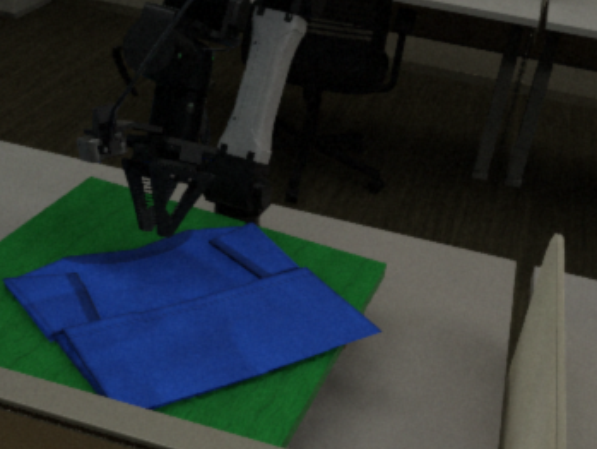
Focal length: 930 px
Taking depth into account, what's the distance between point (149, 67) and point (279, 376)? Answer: The segment joining point (149, 67) and point (279, 376) has a length of 0.33 metres.
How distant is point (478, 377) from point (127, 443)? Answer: The segment joining point (127, 443) and point (478, 377) has a length of 0.64 metres.
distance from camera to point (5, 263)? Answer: Point (5, 263) has a depth from the camera of 1.05 metres.
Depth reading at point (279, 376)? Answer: The z-distance from the camera to point (279, 376) is 0.94 metres.
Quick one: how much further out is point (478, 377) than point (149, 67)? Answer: The range offset of point (478, 377) beyond point (149, 67) is 0.25 metres.
